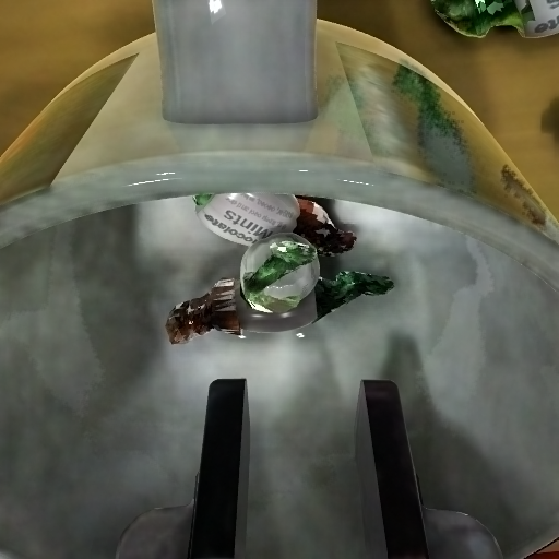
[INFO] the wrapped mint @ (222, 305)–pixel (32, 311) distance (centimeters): 4.6
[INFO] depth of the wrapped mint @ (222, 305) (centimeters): 14.5
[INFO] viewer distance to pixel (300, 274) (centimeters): 12.9
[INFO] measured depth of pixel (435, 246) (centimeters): 14.8
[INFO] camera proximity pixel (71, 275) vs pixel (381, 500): pixel (381, 500)
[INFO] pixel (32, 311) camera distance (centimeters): 12.8
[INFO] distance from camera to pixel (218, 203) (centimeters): 13.3
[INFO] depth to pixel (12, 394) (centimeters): 11.8
